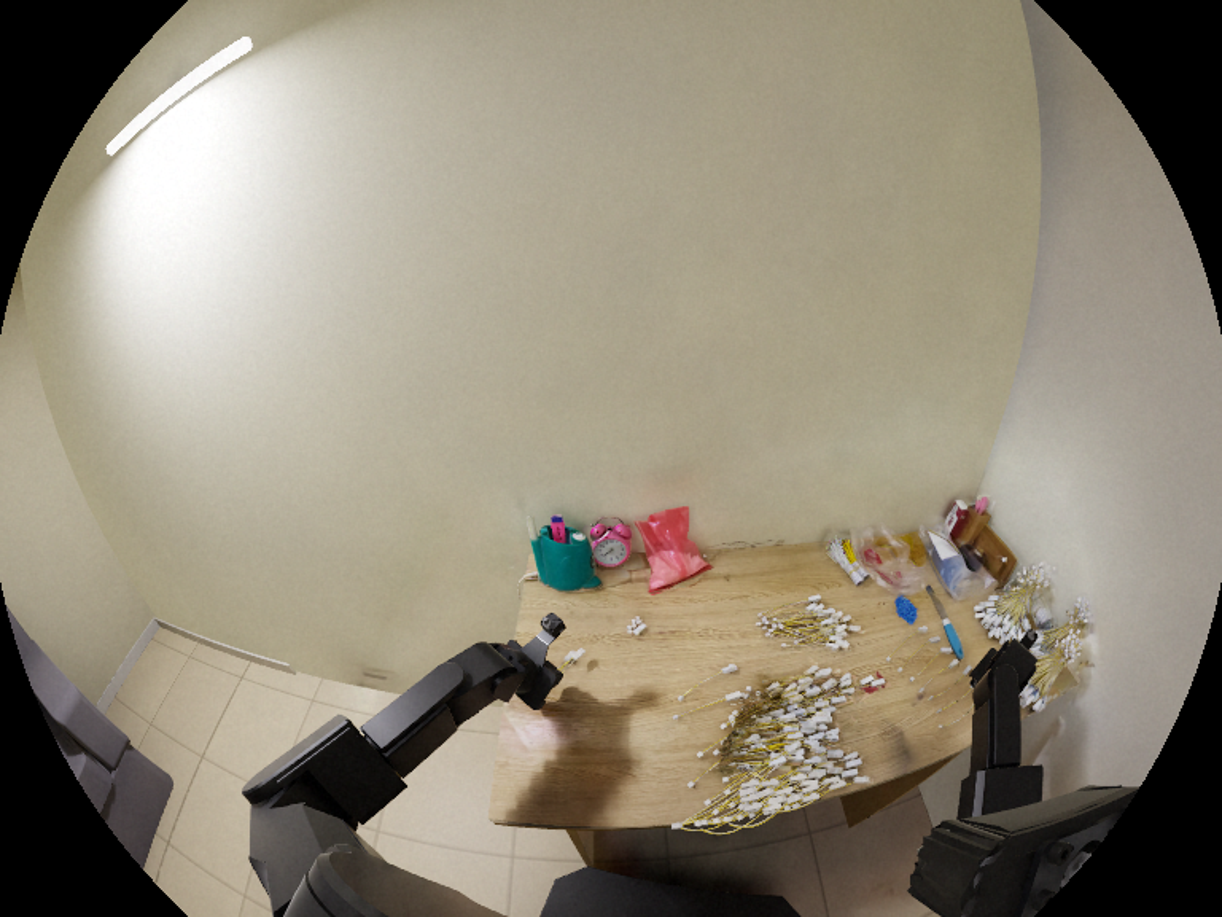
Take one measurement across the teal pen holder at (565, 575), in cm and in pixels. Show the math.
Physical size ≈ 12.3 cm
Edge pixels: (536, 564), (593, 551)
Size in the image = √((593 − 536)² + (564 − 551)²) = 58 px
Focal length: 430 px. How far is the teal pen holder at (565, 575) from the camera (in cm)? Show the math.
Distance = focal length × physical size ÷ size in the image = 430 × 12.3 ÷ 58 = 91.2 cm
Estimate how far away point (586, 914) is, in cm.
58.0
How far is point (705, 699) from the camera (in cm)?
62.9
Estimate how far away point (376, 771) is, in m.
0.32
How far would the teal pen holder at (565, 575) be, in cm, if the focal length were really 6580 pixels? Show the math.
Distance = focal length × physical size ÷ size in the image = 6580 × 12.3 ÷ 58 = 1395.4 cm
